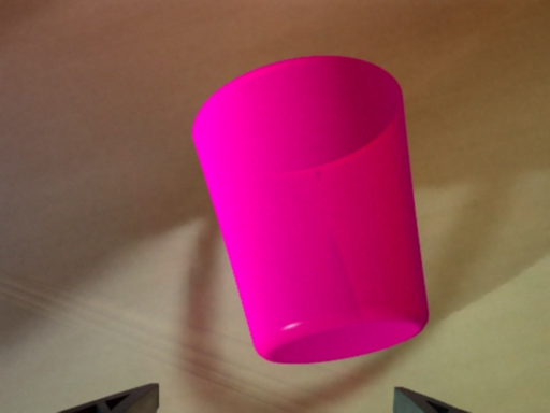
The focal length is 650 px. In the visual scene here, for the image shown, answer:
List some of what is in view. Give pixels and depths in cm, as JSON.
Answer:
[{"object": "pink plastic cup", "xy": [334, 222], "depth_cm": 18.4}]

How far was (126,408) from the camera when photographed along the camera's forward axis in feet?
0.31

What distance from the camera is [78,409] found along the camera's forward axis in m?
0.10

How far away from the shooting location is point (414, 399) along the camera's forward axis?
0.11 metres

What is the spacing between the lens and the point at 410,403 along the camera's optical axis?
4.15 inches

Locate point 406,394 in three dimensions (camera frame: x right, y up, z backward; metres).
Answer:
(0.022, -0.032, -0.110)

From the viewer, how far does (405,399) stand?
10.9cm

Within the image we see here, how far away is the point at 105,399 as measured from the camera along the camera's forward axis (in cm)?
10.1

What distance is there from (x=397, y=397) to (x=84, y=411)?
53 millimetres

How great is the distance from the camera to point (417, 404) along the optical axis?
0.10 meters

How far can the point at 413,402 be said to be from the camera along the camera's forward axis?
0.343ft

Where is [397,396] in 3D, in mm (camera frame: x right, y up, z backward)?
(22, -33, -113)

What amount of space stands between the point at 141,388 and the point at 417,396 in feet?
0.15

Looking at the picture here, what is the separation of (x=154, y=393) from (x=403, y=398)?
4.3 cm
